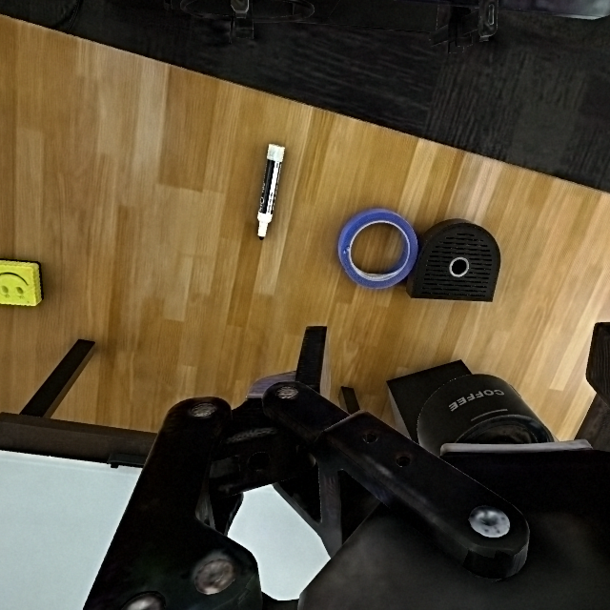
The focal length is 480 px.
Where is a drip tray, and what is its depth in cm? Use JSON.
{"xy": [420, 278], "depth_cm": 64.5}
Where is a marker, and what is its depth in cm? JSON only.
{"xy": [268, 210], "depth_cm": 58.8}
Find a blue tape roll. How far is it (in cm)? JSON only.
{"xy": [343, 254], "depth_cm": 61.9}
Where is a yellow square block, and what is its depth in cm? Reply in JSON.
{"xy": [24, 290], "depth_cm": 56.7}
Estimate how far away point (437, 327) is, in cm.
71.4
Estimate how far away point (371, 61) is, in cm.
123.6
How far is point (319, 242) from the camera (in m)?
0.63
